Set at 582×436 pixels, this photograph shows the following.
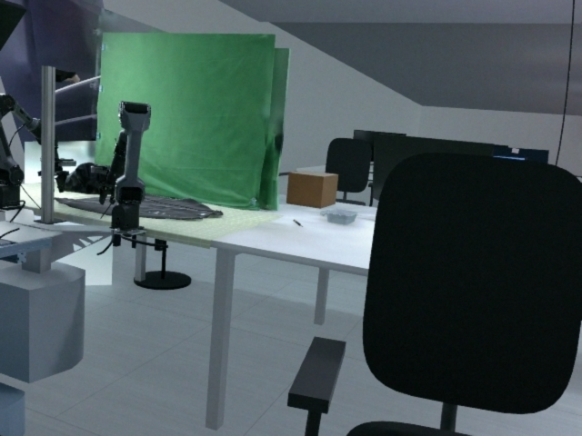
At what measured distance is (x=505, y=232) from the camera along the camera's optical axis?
3.689 ft

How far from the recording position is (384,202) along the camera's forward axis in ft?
3.863

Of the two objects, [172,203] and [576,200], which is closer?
[576,200]

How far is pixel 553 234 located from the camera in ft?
3.625

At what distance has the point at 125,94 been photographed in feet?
8.689

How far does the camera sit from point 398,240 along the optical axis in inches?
46.06

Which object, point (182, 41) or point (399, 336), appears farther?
point (182, 41)

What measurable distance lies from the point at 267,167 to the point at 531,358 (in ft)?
5.200

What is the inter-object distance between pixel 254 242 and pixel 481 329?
2.815ft

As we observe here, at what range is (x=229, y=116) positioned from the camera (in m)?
2.443

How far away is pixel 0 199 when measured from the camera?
6.480ft

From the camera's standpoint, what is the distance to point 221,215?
2.223 metres

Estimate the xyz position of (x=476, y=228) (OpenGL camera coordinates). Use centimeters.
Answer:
(41.2, -2.3, -113.7)

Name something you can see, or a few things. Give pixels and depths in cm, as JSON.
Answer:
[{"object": "dark gray cloth", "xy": [146, 207], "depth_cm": 222.7}, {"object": "carton", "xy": [299, 184], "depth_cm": 272.8}, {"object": "light gray food box", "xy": [346, 218], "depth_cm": 225.1}]

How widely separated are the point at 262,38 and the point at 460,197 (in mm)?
1506

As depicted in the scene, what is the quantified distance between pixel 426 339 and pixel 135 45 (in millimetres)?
2135

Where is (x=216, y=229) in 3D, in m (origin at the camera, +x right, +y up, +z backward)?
(-0.279, -0.043, -1.926)

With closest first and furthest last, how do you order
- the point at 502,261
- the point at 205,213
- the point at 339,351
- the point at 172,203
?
the point at 339,351, the point at 502,261, the point at 205,213, the point at 172,203
